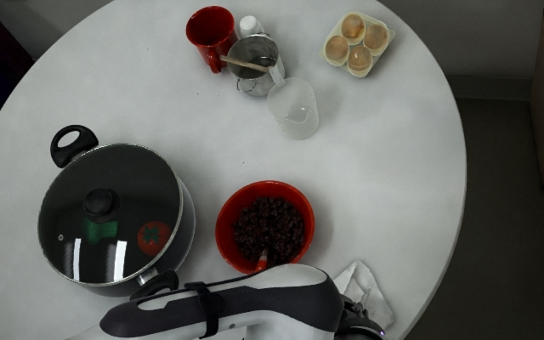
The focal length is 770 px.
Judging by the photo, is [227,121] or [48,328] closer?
[48,328]

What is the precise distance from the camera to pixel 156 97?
56.98 inches

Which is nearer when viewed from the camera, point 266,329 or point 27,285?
point 266,329

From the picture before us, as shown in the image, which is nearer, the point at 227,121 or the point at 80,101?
the point at 227,121

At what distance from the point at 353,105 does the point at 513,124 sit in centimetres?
89.9

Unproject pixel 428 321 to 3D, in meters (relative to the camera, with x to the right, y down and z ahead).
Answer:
(0.388, 0.375, 1.906)

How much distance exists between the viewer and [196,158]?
1370mm

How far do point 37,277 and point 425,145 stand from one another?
0.702m

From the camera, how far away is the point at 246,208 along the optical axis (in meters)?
1.266

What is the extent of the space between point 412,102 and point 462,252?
2.491 ft

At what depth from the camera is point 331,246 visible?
124.2 centimetres

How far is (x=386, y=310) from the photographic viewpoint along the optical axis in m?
1.173

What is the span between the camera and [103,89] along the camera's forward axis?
148.4 centimetres

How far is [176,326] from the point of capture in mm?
724

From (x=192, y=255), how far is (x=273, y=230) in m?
0.149

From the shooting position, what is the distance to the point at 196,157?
137.1 cm

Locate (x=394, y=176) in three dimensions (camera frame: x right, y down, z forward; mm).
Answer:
(203, 11, 1270)
